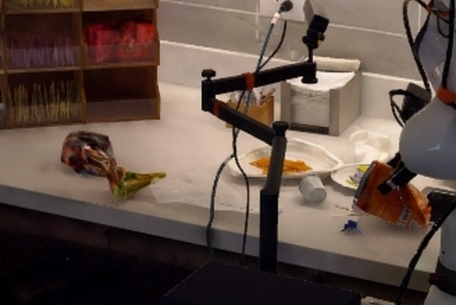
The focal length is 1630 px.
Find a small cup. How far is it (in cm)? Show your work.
Pixel: (314, 195)
Endpoints: (303, 177), (325, 199)
Apparent size = √((325 - 303)² + (199 - 177)²) = 31 px
Actual size ≈ 6.3 cm
Distance = focal length · actual size / apparent size = 1630 · 6.3 / 31 = 331.3 cm
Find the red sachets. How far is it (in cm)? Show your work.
Pixel: (139, 28)
Endpoints: (85, 31), (154, 27)
Apparent size = √((154 - 85)² + (31 - 27)²) = 69 px
Actual size ≈ 15.6 cm
Distance = focal length · actual size / apparent size = 1630 · 15.6 / 69 = 368.5 cm
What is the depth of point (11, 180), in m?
3.307
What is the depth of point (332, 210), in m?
3.206
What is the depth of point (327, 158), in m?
3.430
